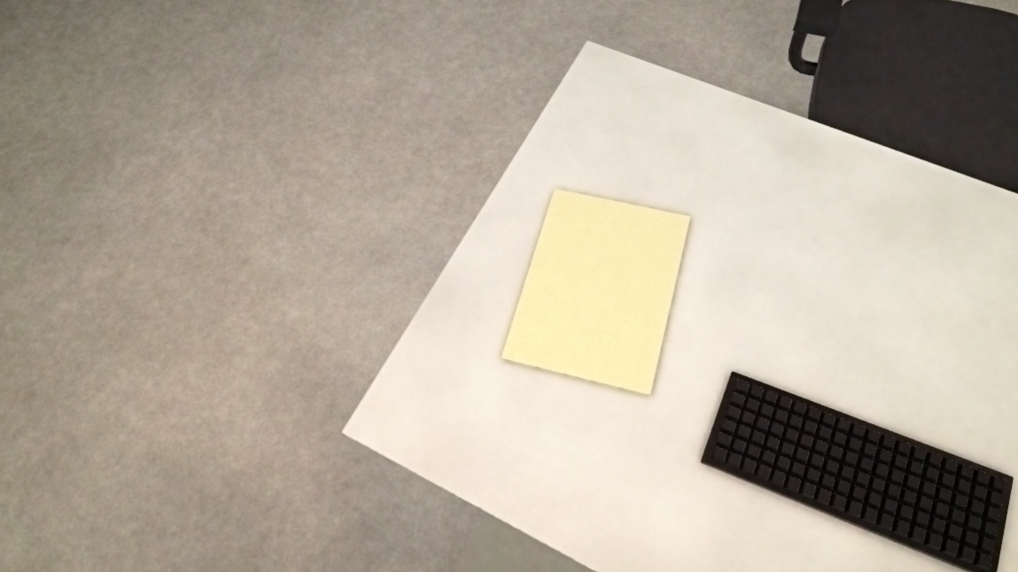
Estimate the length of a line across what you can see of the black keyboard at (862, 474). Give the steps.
Physical size: about 13.0 cm
Endpoints: (845, 522), (881, 427)
Apparent size = sqrt((881 - 845)^2 + (522 - 427)^2) = 102 px
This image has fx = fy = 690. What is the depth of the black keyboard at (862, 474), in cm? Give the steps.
Distance = focal length * physical size / apparent size = 690 * 13.0 / 102 = 87.9 cm
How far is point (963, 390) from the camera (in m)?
0.911
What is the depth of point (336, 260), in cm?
185.3
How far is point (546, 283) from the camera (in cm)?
99.6
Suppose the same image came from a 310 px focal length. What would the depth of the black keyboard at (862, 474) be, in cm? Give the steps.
Distance = focal length * physical size / apparent size = 310 * 13.0 / 102 = 39.5 cm
